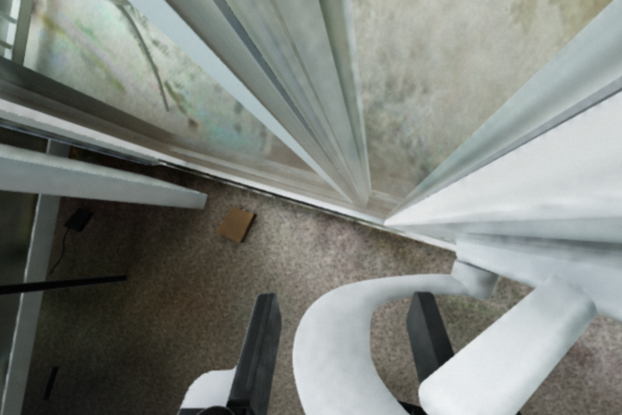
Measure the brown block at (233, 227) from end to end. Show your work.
Actual size: about 13.4 cm
Endpoints: (229, 238), (243, 209)
Size in the image = sqrt((243 - 229)^2 + (238 - 209)^2) = 32 px
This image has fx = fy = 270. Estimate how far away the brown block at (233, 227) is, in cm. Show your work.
Depth = focal length * actual size / size in the image = 270 * 13.4 / 32 = 113.1 cm
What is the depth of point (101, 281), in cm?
112.2
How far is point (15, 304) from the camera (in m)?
1.232
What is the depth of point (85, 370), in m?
1.313
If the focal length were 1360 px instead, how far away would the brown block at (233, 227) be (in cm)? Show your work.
Depth = focal length * actual size / size in the image = 1360 * 13.4 / 32 = 569.5 cm
